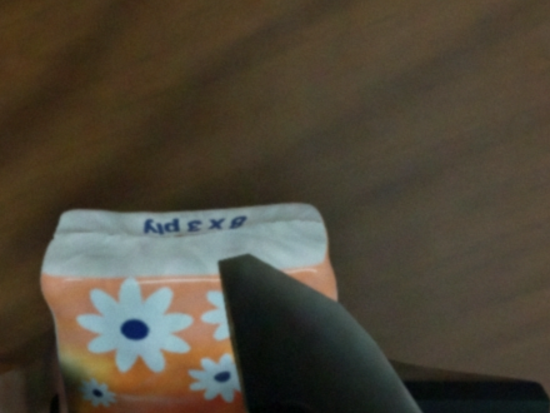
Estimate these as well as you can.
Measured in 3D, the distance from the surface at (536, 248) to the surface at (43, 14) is 5 inches.
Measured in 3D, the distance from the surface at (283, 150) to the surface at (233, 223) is 1 inch.
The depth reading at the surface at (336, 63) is 7 inches.
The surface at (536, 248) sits 8 inches from the camera.
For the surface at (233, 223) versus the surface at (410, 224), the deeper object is the surface at (410, 224).
